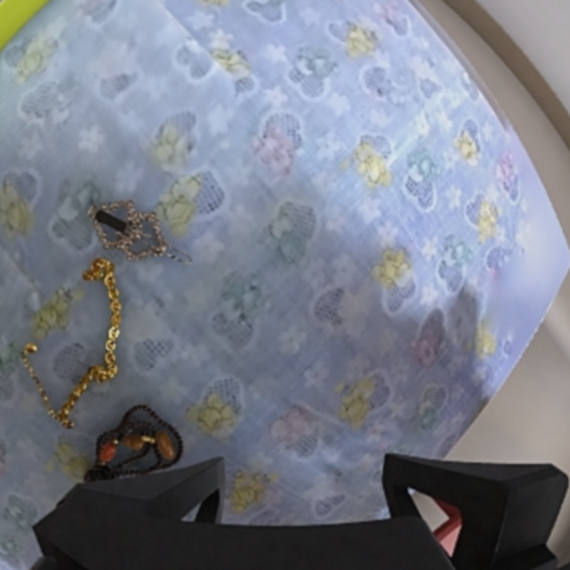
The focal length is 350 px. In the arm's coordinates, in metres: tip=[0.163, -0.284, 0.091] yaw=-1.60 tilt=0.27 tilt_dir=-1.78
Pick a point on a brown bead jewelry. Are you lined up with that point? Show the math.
Brown bead jewelry: pixel (106, 448)
Where the gripper would land: (262, 405)
Gap right in the picture ≈ -0.091 m
Gap up in the picture ≈ -0.017 m
Picture right, in the arm's axes = (cos(yaw), sin(yaw)) = (cos(-1.60), sin(-1.60)) = (-0.029, -1.000)
Picture up, in the arm's axes = (-sin(yaw), cos(yaw)) = (1.000, -0.029)
Move = gap right × picture right + gap up × picture up = -0.091 × (-0.029, -1.000) + (-0.017) × (1.000, -0.029) = (-0.014, 0.091) m
Target = tip + move = (0.163, -0.284) + (-0.014, 0.091) = (0.149, -0.193) m
Distance to move = √((-0.014)² + 0.091²) = 0.092 m
Lined up (within 0.02 m)? 0.092 ≥ 0.02, so no
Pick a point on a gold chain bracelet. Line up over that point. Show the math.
Gold chain bracelet: pixel (109, 345)
Where the gripper would land: (262, 405)
Gap right in the picture ≈ -0.082 m
Gap up in the picture ≈ 0.040 m
Picture right, in the arm's axes = (cos(yaw), sin(yaw)) = (cos(-1.60), sin(-1.60)) = (-0.029, -1.000)
Picture up, in the arm's axes = (-sin(yaw), cos(yaw)) = (1.000, -0.029)
Move = gap right × picture right + gap up × picture up = -0.082 × (-0.029, -1.000) + 0.040 × (1.000, -0.029) = (0.042, 0.081) m
Target = tip + move = (0.163, -0.284) + (0.042, 0.081) = (0.205, -0.203) m
Distance to move = √(0.042² + 0.081²) = 0.091 m
Lined up before moving (within 0.02 m)? 0.091 ≥ 0.02, so no
